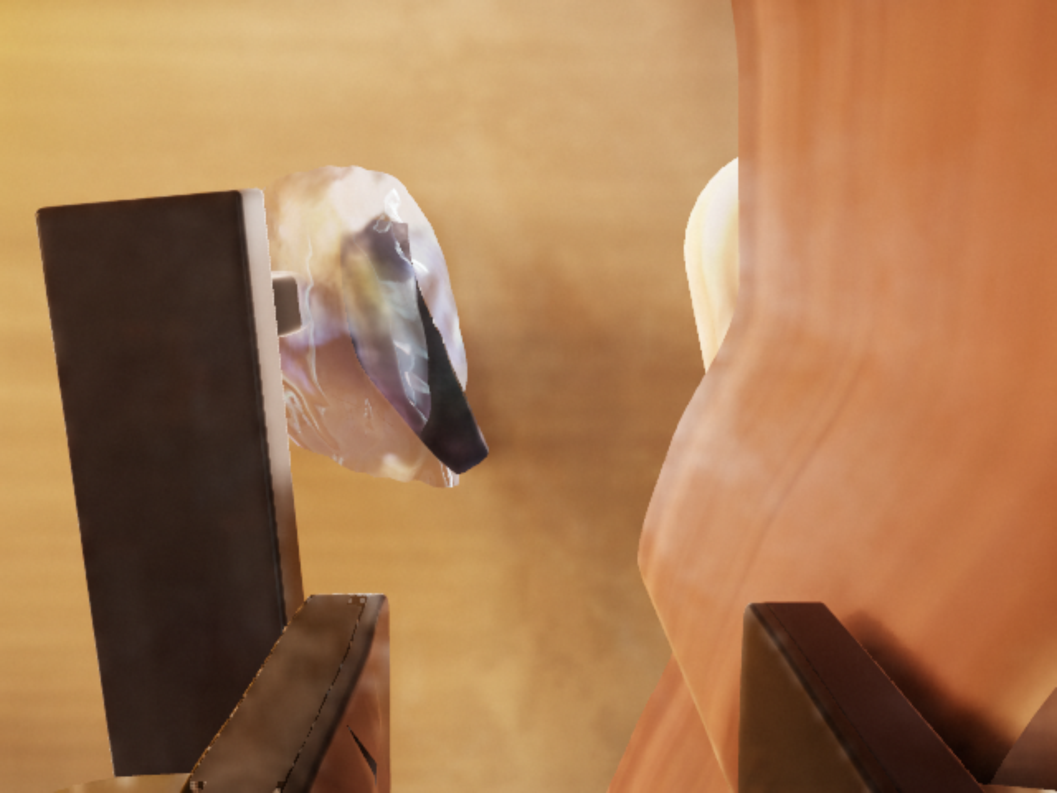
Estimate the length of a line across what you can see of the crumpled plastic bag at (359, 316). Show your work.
True span ~ 14.4 cm
Opposite edges: (325, 167), (397, 480)
Span in pixels = sqrt((397 - 325)**2 + (480 - 167)**2) = 321 px
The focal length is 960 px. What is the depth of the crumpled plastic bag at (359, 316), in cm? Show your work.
Distance from the camera = focal length * true span / span in pixels = 960 * 14.4 / 321 = 43.1 cm
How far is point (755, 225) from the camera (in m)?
0.145
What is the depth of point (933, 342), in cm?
9.4
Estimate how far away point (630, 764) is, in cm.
16.6
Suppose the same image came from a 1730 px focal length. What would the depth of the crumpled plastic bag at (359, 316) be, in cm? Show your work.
Distance from the camera = focal length * true span / span in pixels = 1730 * 14.4 / 321 = 77.6 cm
